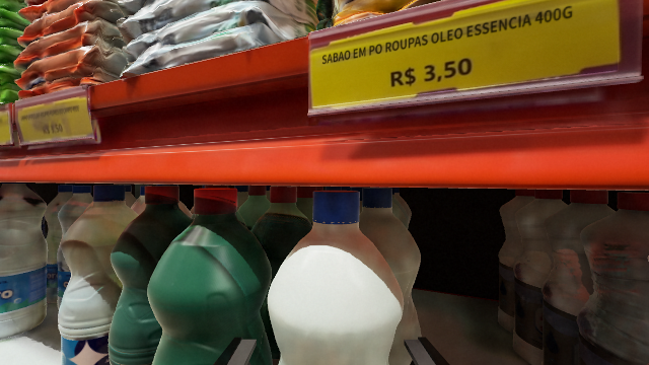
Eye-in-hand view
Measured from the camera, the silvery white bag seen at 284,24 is 0.142 metres away.
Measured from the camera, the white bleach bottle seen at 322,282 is 0.113 metres away.
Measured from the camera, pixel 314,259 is 0.121 metres away.
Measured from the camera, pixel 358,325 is 0.105 metres away.
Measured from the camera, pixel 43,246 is 0.444 metres away.
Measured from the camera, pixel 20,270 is 0.413 metres away.
